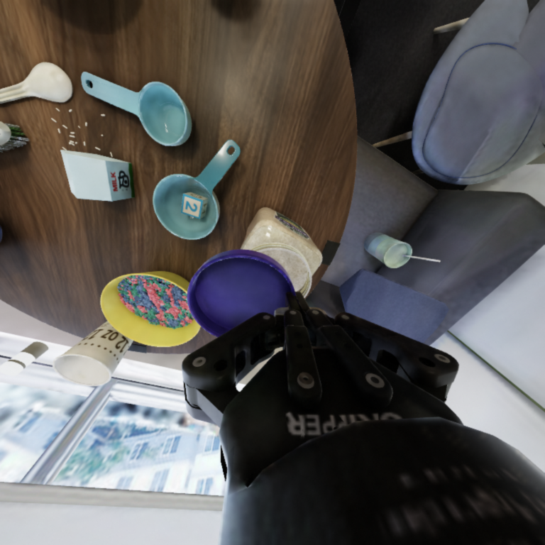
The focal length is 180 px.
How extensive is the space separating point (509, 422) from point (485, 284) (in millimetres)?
594

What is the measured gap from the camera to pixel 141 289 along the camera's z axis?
33.2 cm

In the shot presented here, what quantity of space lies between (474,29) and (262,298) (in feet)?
4.233

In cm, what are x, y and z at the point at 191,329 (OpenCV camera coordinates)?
(-17.3, 12.2, 38.3)

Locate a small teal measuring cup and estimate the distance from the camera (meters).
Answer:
[170,113], 0.252 meters

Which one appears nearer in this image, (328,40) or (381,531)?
(381,531)

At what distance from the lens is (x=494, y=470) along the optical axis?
27 mm

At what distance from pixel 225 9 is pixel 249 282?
32.7 centimetres

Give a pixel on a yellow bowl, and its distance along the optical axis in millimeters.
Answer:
(168, 338), 389 millimeters

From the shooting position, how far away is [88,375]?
34.8 cm

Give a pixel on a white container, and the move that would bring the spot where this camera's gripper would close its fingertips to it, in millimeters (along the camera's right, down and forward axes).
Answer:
[78,369], offset (-389, 158, 176)

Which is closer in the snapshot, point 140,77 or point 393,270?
point 140,77

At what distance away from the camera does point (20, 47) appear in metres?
0.220

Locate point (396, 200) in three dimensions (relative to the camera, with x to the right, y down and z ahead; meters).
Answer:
(0.689, -0.401, 1.001)

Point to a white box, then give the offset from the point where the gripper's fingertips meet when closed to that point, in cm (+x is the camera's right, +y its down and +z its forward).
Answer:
(89,173), offset (-25.1, -15.3, 6.1)

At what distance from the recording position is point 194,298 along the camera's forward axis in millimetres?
164

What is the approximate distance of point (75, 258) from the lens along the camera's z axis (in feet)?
1.140

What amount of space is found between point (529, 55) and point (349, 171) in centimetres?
115.9

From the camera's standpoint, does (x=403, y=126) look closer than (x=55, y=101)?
No

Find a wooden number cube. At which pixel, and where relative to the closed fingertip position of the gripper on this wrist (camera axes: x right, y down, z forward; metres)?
[194, 203], offset (-0.140, -0.135, 0.112)

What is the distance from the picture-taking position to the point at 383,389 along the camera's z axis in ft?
0.205

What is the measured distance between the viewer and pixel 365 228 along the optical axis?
1.067 meters
